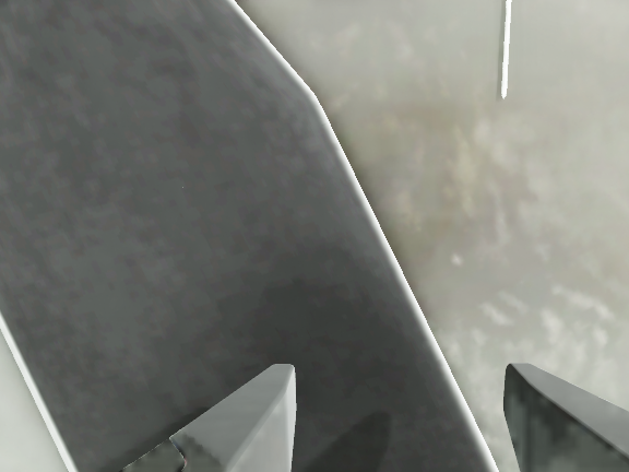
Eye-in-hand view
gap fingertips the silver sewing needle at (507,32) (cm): 7.8
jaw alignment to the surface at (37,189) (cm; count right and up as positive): -7.6, +3.5
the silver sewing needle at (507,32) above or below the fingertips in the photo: above
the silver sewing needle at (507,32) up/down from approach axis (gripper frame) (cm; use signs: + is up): +6.7
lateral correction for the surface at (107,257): left
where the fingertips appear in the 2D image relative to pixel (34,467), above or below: above
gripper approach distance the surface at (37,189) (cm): 2.2
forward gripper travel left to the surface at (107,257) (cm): 2.1
